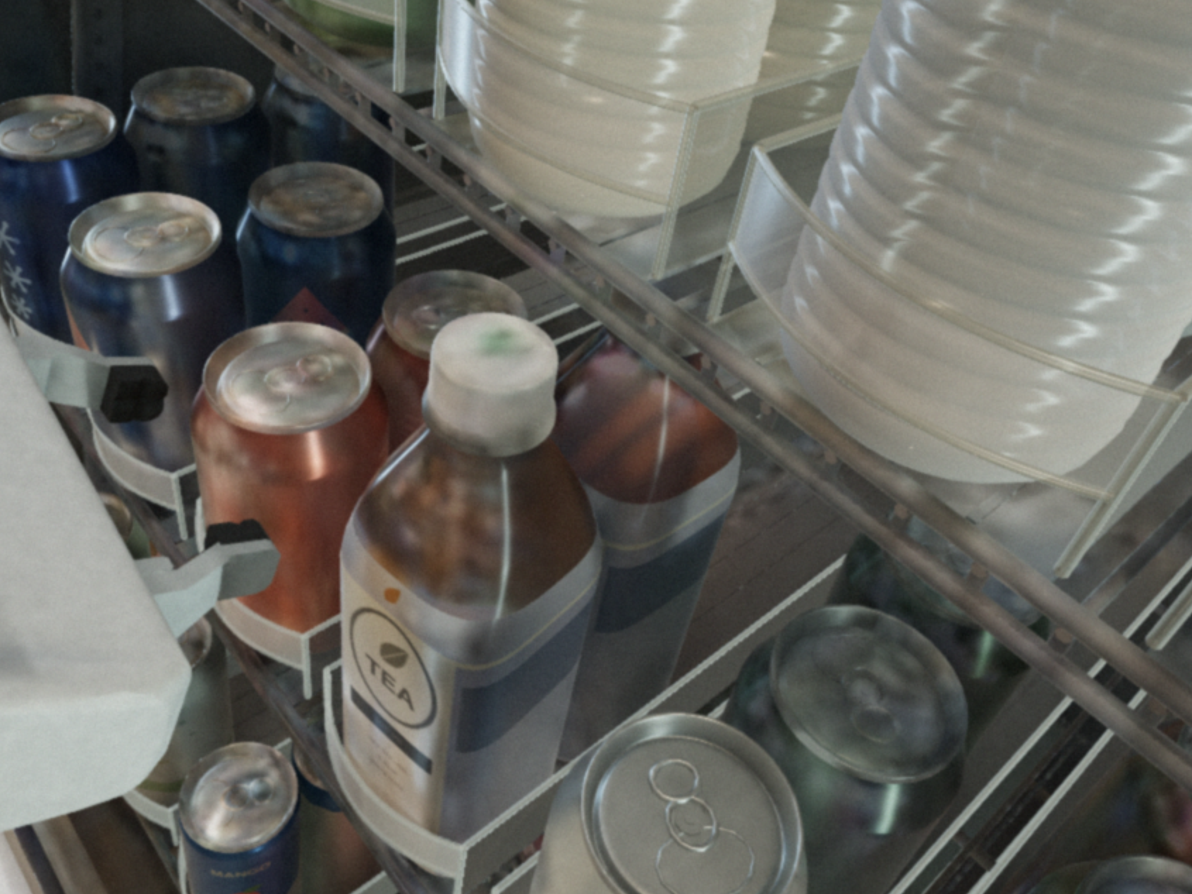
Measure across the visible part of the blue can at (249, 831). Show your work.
Physical size ≈ 5.3 cm
Endpoints: (180, 833), (300, 831)
Apparent size = sqrt((300 - 180)^2 + (833 - 831)^2) = 120 px
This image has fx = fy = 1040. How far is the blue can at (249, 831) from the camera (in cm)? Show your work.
Distance from the camera = focal length * physical size / apparent size = 1040 * 5.3 / 120 = 45.9 cm
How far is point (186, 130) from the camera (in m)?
0.463
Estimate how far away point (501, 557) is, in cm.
25.3
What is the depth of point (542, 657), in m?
0.286
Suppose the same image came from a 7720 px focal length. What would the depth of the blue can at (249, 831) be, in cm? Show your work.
Distance from the camera = focal length * physical size / apparent size = 7720 * 5.3 / 120 = 341.0 cm
